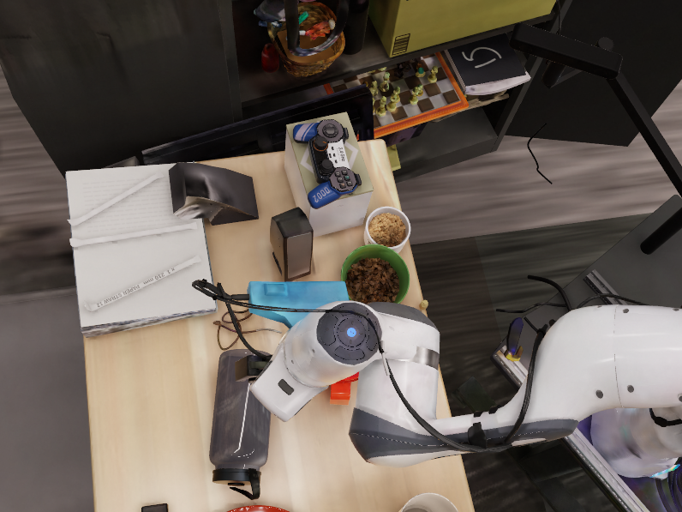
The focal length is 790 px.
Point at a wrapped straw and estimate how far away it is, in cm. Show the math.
Location: (95, 306)
Edges: (85, 307), (201, 260)
Apparent size = √((201 - 85)² + (307 - 260)²) = 125 px
True size ≈ 20.0 cm
Distance = focal length · true size / apparent size = 790 · 20.0 / 125 = 126.4 cm
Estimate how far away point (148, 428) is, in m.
1.27
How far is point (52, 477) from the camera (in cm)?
212.2
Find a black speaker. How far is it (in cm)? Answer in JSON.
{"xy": [297, 238], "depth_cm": 127.9}
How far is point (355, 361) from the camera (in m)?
0.85
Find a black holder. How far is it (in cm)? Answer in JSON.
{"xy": [187, 183], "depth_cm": 132.5}
